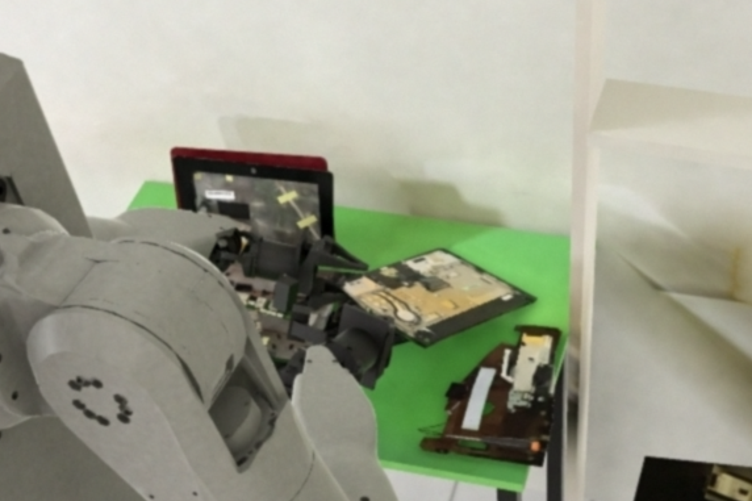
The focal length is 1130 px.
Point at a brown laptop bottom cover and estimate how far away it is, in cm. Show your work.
Pixel: (510, 392)
Edge pixels: (450, 384), (553, 397)
Size in pixels = √((553 - 450)² + (397 - 384)²) = 104 px
Actual size ≈ 14.7 cm
Depth = focal length · actual size / size in pixels = 1130 · 14.7 / 104 = 159.7 cm
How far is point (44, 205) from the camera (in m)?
0.830
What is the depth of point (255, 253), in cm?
159.8
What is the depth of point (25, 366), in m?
0.751
